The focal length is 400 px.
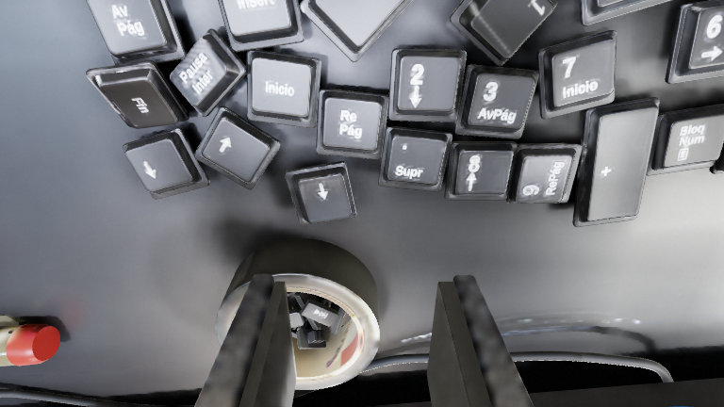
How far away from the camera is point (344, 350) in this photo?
0.447 feet

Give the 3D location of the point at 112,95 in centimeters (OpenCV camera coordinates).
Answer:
(-6.0, -2.6, 9.6)

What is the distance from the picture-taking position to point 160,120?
102 mm

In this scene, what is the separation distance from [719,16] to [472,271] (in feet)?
0.295

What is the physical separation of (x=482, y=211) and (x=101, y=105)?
113 millimetres

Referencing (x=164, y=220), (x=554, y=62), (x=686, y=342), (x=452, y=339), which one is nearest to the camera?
(x=452, y=339)

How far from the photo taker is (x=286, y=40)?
94 mm

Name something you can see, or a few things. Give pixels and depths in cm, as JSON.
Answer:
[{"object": "home keycap", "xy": [294, 100], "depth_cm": 9.8}]

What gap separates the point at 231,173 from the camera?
10.9 centimetres

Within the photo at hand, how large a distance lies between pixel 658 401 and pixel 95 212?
195 millimetres

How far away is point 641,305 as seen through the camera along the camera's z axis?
142 mm

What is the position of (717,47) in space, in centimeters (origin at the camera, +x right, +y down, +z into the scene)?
(8.1, -3.5, 9.0)

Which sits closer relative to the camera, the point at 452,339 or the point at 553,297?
the point at 452,339

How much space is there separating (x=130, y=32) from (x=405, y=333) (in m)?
0.127

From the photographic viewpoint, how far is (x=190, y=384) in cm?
16.5

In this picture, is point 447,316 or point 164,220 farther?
point 164,220

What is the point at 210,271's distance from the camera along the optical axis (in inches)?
5.35

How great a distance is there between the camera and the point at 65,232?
129 millimetres
